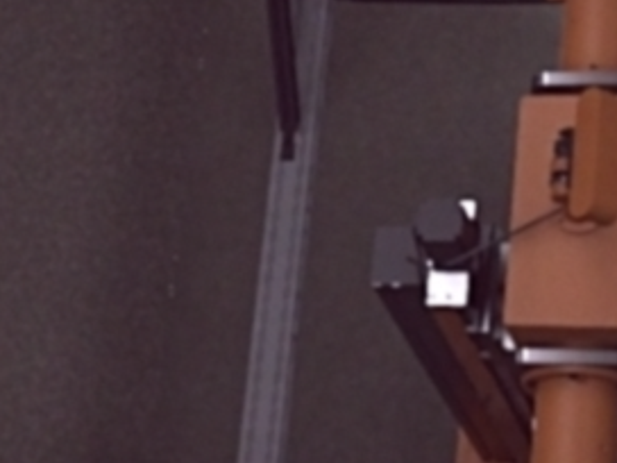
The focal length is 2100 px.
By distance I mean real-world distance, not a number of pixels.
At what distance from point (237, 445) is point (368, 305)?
0.363 metres

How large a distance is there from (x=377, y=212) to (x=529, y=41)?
44.9cm

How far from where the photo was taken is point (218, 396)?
13.030ft

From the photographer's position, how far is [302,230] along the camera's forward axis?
4037 millimetres

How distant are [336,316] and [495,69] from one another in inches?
22.82

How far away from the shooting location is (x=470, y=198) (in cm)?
399.5

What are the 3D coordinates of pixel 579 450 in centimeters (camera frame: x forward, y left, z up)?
(242.4, -31.4, -25.4)

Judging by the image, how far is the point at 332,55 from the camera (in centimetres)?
418.6

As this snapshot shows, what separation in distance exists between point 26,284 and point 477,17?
1.039m

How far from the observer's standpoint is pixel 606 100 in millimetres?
2340

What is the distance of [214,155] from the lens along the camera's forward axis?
4.167m

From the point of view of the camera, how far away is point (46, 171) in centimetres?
424.9

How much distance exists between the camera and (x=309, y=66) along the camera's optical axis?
416.7 centimetres

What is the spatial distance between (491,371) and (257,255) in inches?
48.38

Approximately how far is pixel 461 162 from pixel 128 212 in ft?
2.211

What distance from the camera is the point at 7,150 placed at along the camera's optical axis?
14.075ft

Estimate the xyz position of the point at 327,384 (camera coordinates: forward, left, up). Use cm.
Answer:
(392.5, -3.6, -28.7)

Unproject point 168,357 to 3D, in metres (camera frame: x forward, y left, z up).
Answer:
(4.027, 0.268, -0.242)
